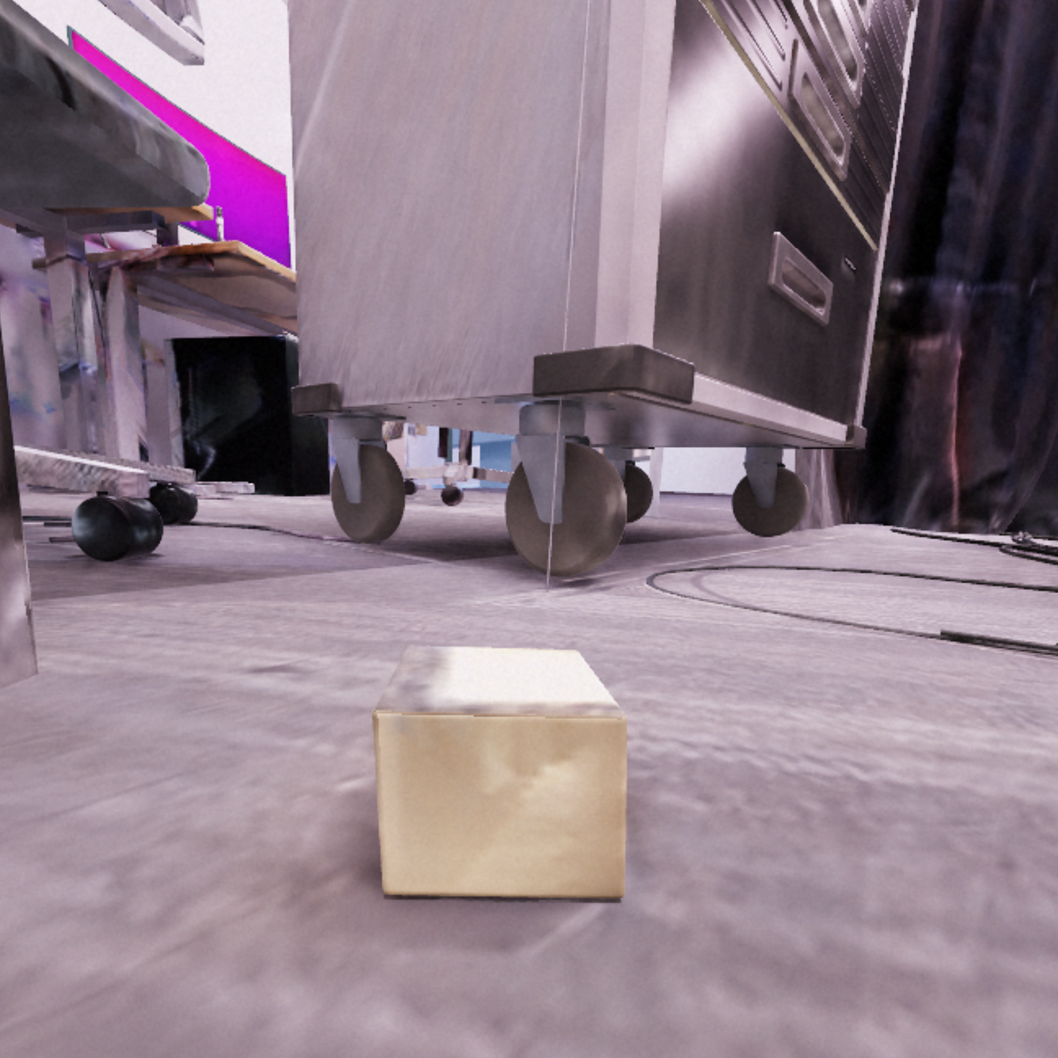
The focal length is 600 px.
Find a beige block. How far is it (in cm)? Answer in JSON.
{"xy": [459, 805], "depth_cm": 13.2}
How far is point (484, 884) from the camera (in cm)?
13.5
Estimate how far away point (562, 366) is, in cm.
45.5
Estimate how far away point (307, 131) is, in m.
0.647
